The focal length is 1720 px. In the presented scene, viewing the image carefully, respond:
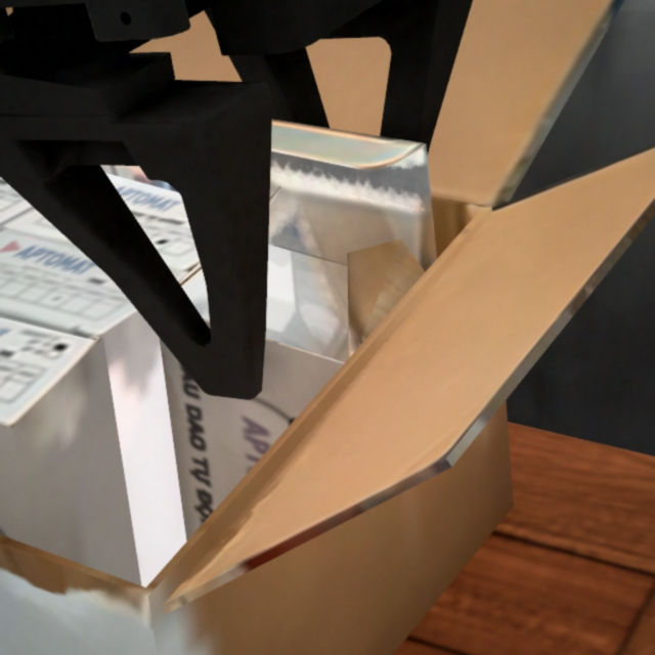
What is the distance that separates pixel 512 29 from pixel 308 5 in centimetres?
12.8

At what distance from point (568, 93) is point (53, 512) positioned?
0.538 feet

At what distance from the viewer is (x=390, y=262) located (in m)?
0.381

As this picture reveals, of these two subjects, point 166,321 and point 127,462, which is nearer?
point 166,321

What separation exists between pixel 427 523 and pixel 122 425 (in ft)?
0.246

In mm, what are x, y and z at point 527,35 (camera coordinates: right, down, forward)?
(52, -75, 444)

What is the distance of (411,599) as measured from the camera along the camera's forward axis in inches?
15.97

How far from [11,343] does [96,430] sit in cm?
2.7

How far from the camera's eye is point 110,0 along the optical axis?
0.307 metres

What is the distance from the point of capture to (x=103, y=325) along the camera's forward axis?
0.384m

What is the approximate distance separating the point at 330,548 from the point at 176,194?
122mm

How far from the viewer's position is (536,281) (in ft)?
1.139

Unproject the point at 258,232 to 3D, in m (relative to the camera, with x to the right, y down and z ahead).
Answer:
(-0.014, -0.019, 0.340)

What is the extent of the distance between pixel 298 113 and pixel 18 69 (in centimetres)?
8.7

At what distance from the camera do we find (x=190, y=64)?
471 mm

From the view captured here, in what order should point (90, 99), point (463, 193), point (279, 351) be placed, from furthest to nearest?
point (463, 193), point (279, 351), point (90, 99)

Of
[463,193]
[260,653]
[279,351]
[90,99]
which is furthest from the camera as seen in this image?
[463,193]

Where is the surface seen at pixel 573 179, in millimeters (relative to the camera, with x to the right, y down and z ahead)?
(56, -34, 392)

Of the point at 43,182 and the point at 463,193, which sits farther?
the point at 463,193

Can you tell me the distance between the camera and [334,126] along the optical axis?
0.441 m

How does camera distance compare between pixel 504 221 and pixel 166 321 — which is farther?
pixel 504 221

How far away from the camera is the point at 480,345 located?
0.329m

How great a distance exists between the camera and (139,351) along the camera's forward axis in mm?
394
